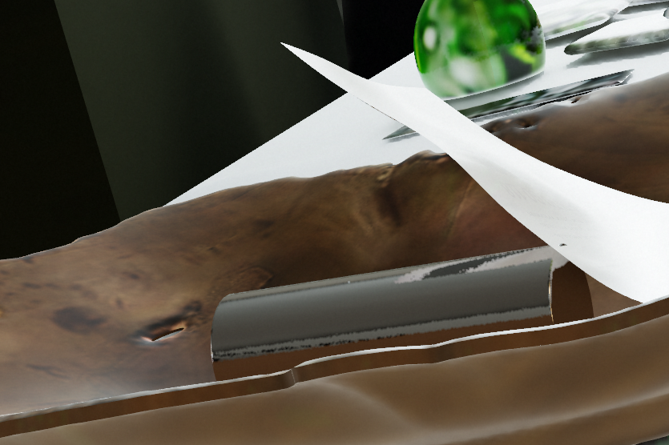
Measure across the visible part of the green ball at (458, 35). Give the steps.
True size: about 6.1 cm
Endpoints: (413, 48), (536, 14)
Size in the image = sqrt((536 - 413)^2 + (48 - 14)^2) = 128 px
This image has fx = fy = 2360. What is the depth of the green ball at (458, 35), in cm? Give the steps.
Depth = focal length * true size / size in the image = 2360 * 6.1 / 128 = 112.5 cm
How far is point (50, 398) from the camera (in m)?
0.528
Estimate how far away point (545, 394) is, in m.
0.422
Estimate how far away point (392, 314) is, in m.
0.493
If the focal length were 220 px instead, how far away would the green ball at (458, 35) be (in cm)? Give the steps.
Depth = focal length * true size / size in the image = 220 * 6.1 / 128 = 10.5 cm
